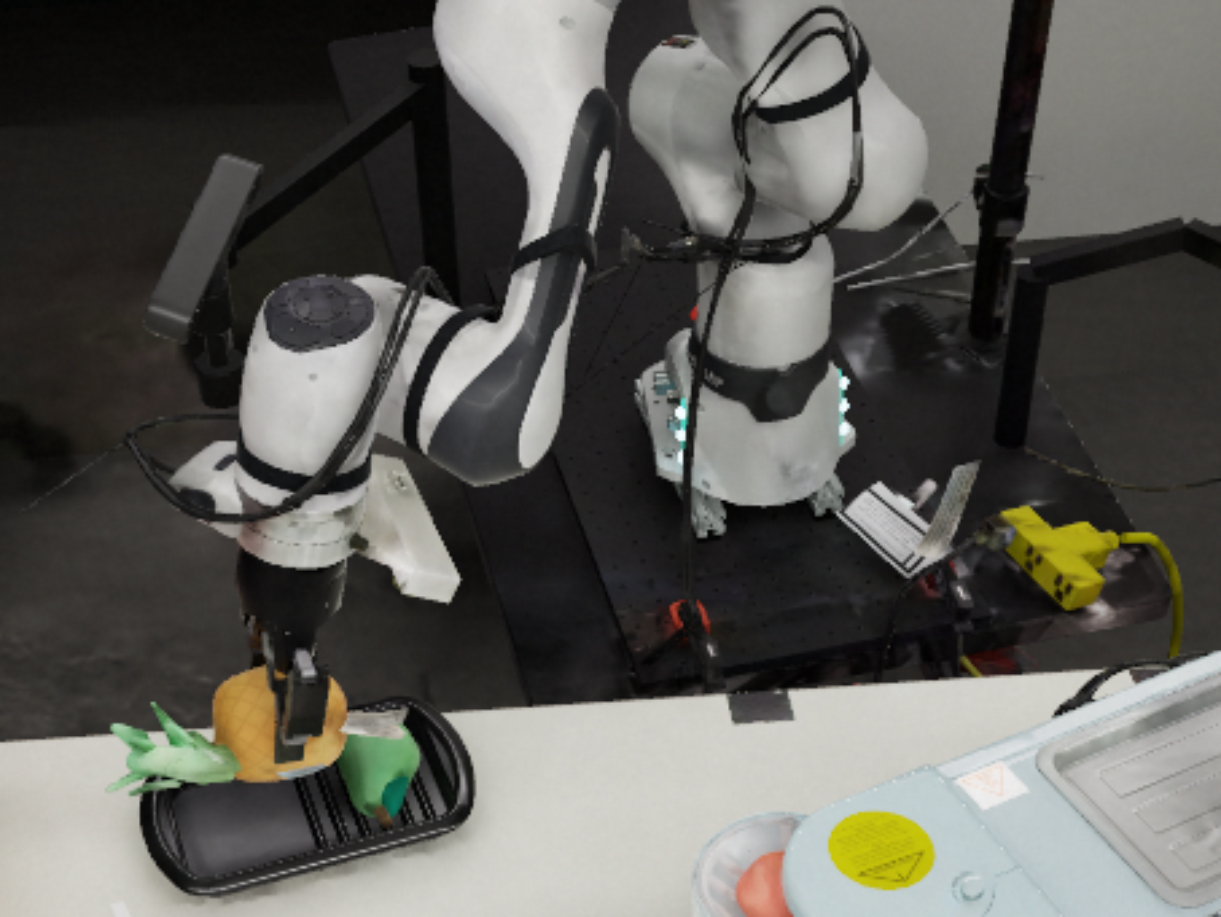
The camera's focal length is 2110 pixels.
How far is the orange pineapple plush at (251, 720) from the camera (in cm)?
149.4
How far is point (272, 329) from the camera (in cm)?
129.5
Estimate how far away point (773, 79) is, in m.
1.555
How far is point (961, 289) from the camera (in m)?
2.176
